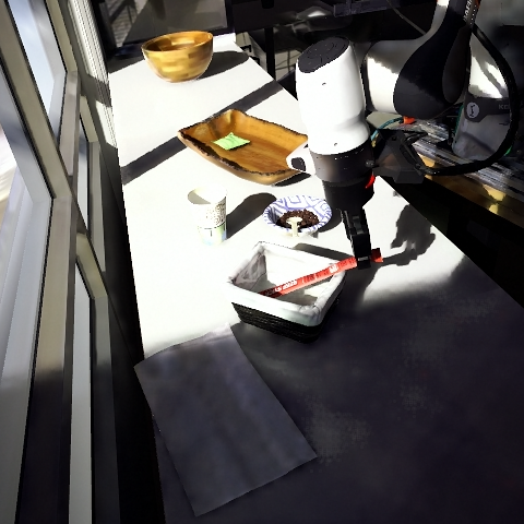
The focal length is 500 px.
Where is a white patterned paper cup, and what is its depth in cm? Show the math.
Pixel: (212, 223)
Opposite edges: (206, 183), (206, 244)
Apparent size = 244 - 183 = 61 px
Real size ≈ 13.5 cm
Distance = focal length × real size / apparent size = 500 × 13.5 / 61 = 110.7 cm
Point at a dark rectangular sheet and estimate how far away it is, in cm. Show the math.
Pixel: (217, 426)
Opposite edges: (165, 440), (269, 389)
Apparent size = √((269 - 165)² + (440 - 389)²) = 116 px
Real size ≈ 17.6 cm
Distance = focal length × real size / apparent size = 500 × 17.6 / 116 = 75.9 cm
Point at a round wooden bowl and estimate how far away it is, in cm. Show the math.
Pixel: (192, 57)
Opposite edges: (146, 63), (212, 51)
Apparent size = √((212 - 146)² + (63 - 51)²) = 67 px
Real size ≈ 27.5 cm
Distance = focal length × real size / apparent size = 500 × 27.5 / 67 = 205.2 cm
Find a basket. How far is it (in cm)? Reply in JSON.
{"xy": [278, 323], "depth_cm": 85.1}
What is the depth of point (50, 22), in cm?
212.5
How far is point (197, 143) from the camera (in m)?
1.528
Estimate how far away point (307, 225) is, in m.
1.119
